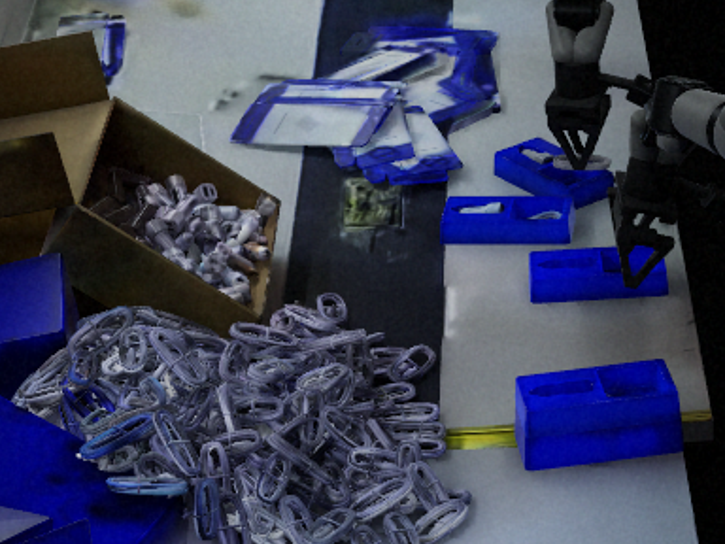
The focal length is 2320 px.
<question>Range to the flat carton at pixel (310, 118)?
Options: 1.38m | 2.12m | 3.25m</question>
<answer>3.25m</answer>
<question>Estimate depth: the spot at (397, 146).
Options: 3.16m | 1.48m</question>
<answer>3.16m</answer>
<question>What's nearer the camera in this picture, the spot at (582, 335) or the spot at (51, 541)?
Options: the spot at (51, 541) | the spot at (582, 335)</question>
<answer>the spot at (51, 541)</answer>
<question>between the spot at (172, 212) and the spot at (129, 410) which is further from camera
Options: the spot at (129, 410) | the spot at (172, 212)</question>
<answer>the spot at (172, 212)</answer>
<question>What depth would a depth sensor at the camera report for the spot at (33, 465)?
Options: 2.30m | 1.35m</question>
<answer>2.30m</answer>
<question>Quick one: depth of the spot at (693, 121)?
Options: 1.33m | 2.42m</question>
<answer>2.42m</answer>
